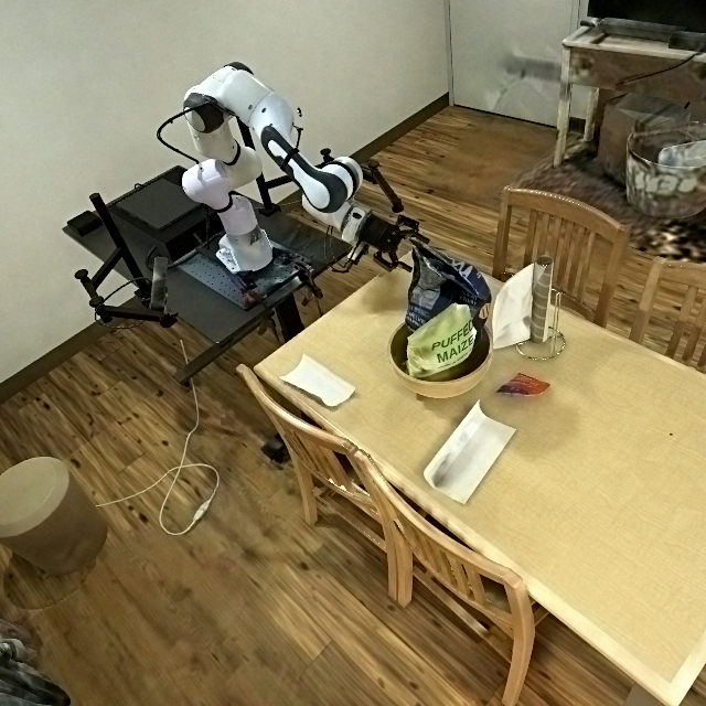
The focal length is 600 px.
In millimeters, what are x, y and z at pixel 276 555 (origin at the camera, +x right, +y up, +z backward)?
(-285, -754, -2224)

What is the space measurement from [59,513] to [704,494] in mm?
1992

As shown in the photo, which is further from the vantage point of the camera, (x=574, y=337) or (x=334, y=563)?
(x=334, y=563)

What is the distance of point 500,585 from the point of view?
1559 millimetres

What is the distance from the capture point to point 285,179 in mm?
2324

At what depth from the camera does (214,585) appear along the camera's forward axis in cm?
218.2

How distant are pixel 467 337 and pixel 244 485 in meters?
1.39

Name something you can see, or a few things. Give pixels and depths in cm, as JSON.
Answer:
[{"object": "white paper", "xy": [464, 464], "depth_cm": 145.7}, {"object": "chair", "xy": [494, 578], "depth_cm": 118.6}]

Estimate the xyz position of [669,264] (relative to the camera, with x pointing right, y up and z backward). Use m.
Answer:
(0.892, 0.251, -1.686)

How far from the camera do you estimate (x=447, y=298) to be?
5.137 ft

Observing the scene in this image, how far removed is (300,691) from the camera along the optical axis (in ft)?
6.19

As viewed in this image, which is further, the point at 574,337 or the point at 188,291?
the point at 188,291

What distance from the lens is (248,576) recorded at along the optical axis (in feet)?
7.17

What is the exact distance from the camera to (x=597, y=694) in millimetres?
1749

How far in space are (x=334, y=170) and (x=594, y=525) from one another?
1002mm

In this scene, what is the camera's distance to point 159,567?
2269 millimetres

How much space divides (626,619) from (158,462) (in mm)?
2016
